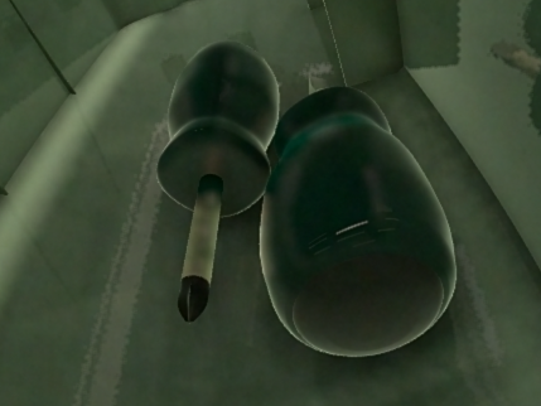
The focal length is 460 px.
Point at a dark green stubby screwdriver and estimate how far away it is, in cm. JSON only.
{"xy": [337, 168], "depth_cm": 6.9}
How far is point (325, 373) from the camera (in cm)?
7.6
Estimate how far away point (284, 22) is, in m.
0.246
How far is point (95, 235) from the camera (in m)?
0.141
